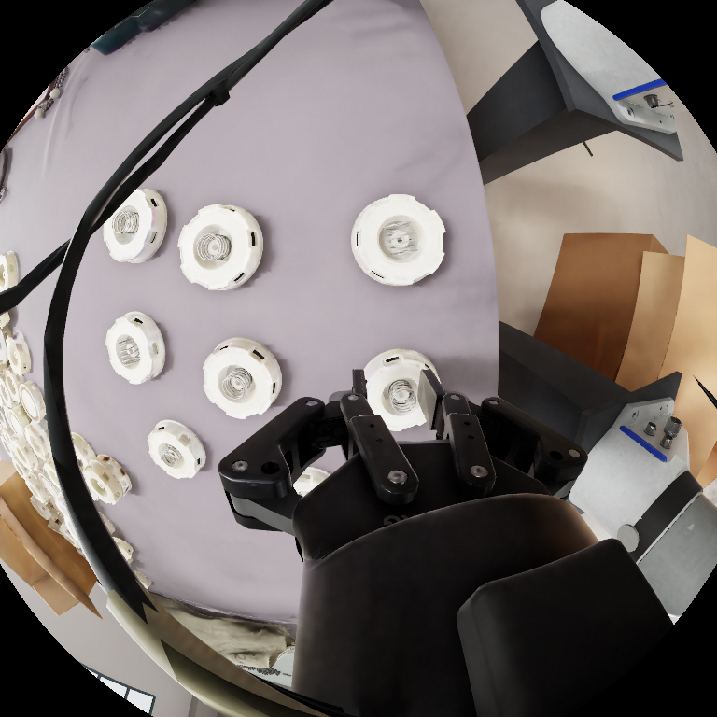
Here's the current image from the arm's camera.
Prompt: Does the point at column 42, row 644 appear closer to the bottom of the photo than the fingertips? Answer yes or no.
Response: yes

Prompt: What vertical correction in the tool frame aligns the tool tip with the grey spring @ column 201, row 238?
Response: 9.6 cm up

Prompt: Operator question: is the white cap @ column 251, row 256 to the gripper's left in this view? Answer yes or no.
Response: yes

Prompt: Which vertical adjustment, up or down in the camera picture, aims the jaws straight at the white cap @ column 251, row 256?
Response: up

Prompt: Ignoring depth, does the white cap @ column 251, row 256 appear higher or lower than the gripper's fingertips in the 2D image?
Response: higher

